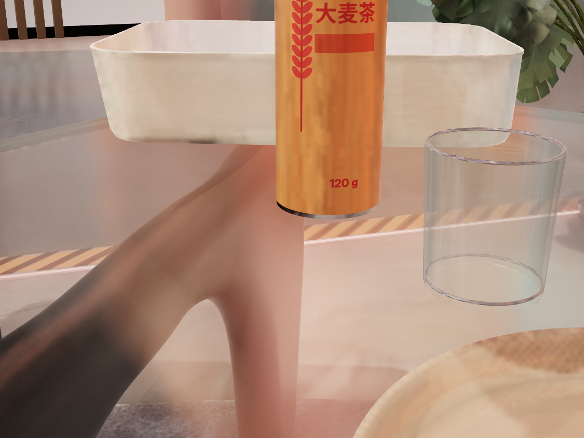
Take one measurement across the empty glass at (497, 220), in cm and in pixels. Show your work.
Actual size ≈ 5.7 cm
Opposite edges: (423, 217), (555, 223)
Size in pixels = √((555 - 423)² + (223 - 217)²) = 132 px
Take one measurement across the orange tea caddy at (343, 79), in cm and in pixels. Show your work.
Actual size ≈ 6.4 cm
Opposite edges: (275, 79), (384, 79)
Size in pixels = 384 - 275 = 109 px
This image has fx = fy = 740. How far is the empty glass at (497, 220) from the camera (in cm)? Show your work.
Distance = focal length · actual size / size in pixels = 740 · 5.7 / 132 = 32.0 cm
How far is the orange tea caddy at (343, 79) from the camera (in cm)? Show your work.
Distance = focal length · actual size / size in pixels = 740 · 6.4 / 109 = 43.4 cm
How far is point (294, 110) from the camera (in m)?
0.42
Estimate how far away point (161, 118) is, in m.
0.58
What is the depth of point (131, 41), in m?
0.70
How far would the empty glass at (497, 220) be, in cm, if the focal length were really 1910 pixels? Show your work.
Distance = focal length · actual size / size in pixels = 1910 · 5.7 / 132 = 82.5 cm
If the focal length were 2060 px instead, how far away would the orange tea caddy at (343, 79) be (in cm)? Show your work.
Distance = focal length · actual size / size in pixels = 2060 · 6.4 / 109 = 121.0 cm
